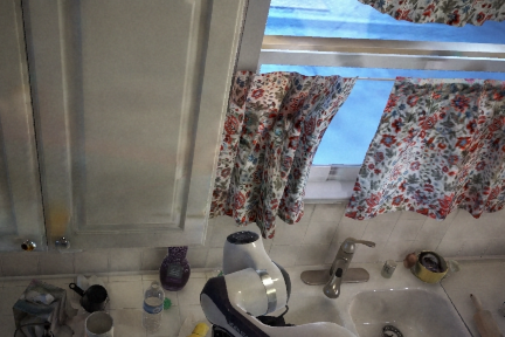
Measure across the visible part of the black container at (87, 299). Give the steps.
Actual size ≈ 7.6 cm
Endpoints: (87, 311), (88, 287)
Size in the image = √((88 - 87)² + (311 - 287)²) = 24 px
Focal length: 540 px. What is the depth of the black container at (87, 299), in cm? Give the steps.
Distance = focal length · actual size / size in the image = 540 · 7.6 / 24 = 171.0 cm
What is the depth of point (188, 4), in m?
0.941
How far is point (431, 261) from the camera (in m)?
2.037
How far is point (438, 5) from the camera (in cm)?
131.4
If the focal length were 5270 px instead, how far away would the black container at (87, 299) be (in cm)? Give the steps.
Distance = focal length · actual size / size in the image = 5270 · 7.6 / 24 = 1668.8 cm
